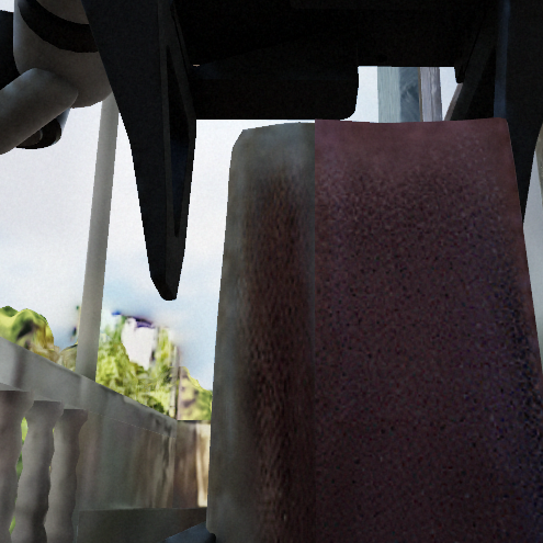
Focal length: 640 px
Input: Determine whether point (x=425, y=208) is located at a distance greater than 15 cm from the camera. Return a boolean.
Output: False
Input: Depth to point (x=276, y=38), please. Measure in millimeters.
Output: Roughly 207 mm
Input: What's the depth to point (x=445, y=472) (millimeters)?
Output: Roughly 82 mm
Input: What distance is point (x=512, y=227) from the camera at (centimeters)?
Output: Roughly 9.2 cm
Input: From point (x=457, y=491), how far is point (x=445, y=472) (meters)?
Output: Roughly 0.003 m
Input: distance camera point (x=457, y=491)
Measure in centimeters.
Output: Roughly 8.1 cm
